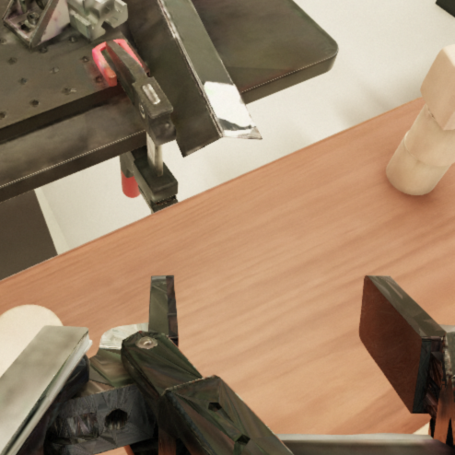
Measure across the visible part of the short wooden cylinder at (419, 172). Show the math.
Physical span ≈ 2.9 cm
Opposite edges: (394, 153), (435, 185)
Span in the image = √((435 - 394)² + (185 - 153)²) = 52 px
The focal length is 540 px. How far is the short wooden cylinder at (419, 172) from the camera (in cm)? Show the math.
Distance from the camera = focal length × physical span / span in the image = 540 × 2.9 / 52 = 30.1 cm
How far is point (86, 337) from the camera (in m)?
0.114
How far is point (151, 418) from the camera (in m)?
0.116
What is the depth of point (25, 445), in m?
0.088
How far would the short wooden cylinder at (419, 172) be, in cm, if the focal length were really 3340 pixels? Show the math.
Distance from the camera = focal length × physical span / span in the image = 3340 × 2.9 / 52 = 186.3 cm
